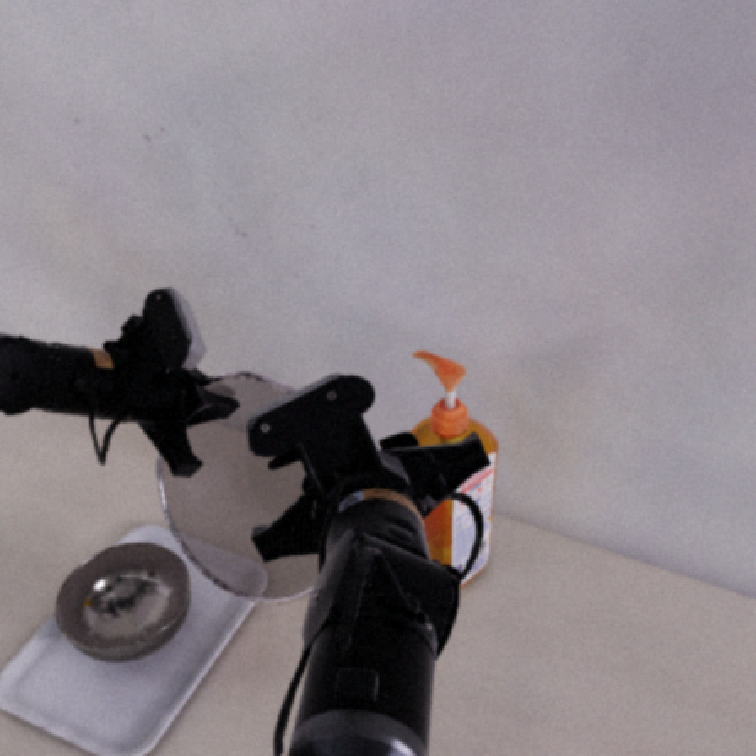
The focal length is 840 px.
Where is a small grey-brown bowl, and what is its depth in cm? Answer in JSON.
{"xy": [135, 610], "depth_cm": 90.4}
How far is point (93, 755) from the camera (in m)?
0.809
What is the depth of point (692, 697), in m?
0.840
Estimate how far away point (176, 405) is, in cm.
72.4
